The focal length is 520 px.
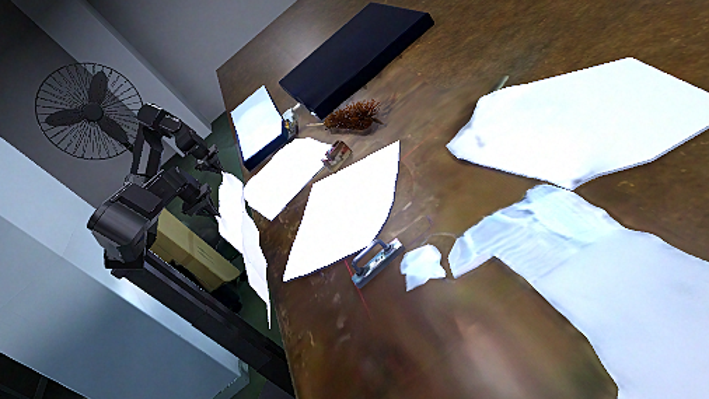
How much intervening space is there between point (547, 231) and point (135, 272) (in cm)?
133.4

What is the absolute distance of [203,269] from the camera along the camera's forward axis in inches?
137.69

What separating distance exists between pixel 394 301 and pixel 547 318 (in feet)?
1.545

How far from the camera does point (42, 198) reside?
2723 millimetres

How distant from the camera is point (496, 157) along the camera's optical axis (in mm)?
1615

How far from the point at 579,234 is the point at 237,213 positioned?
1.148 meters

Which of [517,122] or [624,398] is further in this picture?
[517,122]

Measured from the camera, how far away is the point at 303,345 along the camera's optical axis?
1590 mm

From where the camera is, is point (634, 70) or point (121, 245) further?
point (634, 70)

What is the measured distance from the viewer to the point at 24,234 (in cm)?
243.3

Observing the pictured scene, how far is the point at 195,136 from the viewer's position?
74.93 inches

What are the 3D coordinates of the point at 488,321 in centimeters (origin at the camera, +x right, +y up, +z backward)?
(32.0, -29.1, -121.0)

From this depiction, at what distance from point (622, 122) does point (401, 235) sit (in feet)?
2.379

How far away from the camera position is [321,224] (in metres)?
2.012

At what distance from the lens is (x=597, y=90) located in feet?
5.022

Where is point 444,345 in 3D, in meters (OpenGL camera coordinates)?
(0.221, -0.356, -1.244)

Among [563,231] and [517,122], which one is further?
[517,122]
